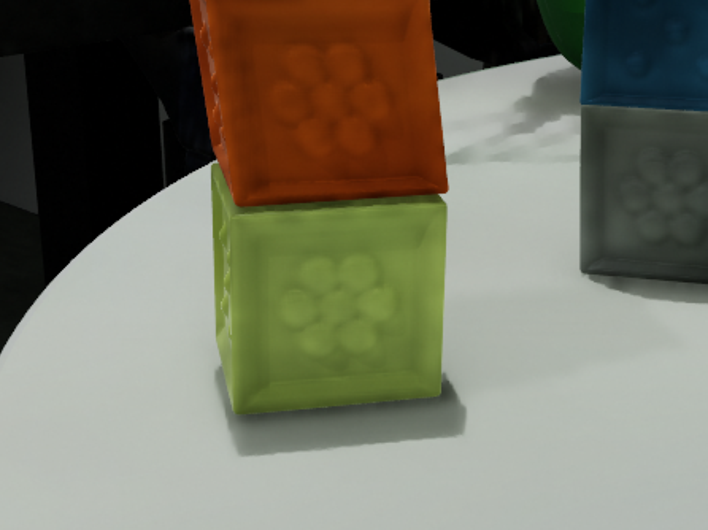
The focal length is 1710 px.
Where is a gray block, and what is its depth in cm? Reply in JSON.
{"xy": [694, 178], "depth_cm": 51.9}
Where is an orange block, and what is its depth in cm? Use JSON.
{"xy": [364, 99], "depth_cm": 41.3}
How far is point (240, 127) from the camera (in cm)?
40.9
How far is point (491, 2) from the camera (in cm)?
97.1
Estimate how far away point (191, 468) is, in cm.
40.6
